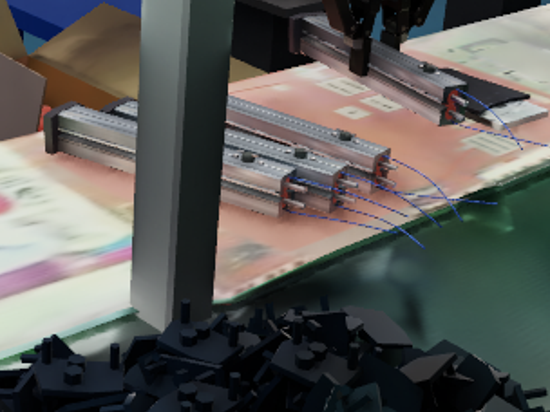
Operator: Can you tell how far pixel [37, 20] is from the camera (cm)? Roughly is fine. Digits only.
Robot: 238
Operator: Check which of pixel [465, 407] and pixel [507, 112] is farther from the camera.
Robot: pixel [507, 112]
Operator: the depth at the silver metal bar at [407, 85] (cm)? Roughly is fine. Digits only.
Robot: 115
